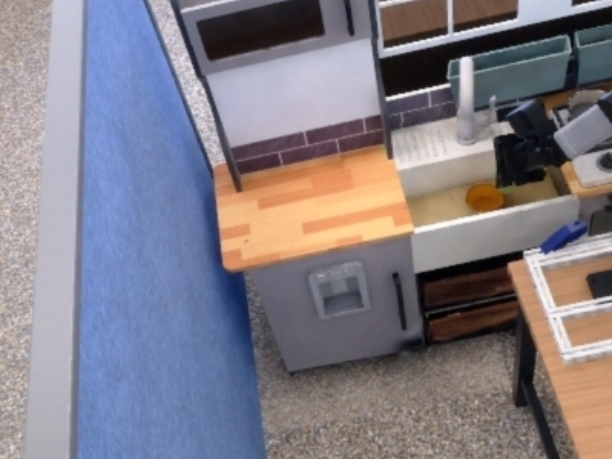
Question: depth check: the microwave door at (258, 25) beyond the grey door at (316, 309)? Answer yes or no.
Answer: No.

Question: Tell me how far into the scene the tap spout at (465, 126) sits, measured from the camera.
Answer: Maybe 162 centimetres.

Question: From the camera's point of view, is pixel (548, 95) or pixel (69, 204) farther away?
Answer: Pixel (548, 95).

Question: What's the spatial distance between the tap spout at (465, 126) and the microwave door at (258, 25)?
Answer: About 44 centimetres.

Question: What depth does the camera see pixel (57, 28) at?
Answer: 112 centimetres.

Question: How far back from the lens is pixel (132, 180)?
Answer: About 123 centimetres.

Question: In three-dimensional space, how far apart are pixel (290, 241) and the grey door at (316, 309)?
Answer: That's roughly 23 centimetres.

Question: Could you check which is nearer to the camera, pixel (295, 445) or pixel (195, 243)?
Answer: Pixel (195, 243) is closest.

